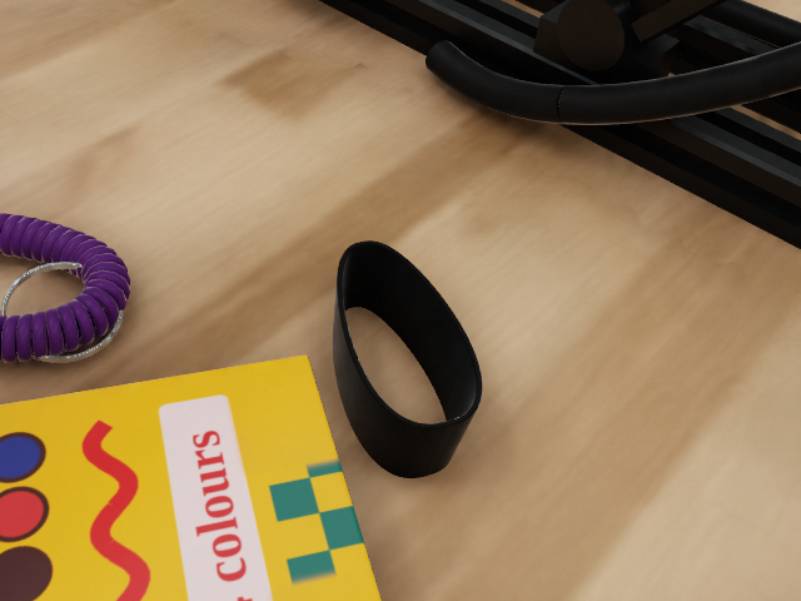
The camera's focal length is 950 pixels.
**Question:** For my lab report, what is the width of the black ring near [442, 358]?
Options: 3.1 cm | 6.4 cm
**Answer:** 3.1 cm

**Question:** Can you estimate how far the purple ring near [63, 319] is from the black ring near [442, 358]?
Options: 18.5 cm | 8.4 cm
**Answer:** 8.4 cm

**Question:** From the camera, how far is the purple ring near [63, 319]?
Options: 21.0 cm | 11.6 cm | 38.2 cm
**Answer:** 21.0 cm

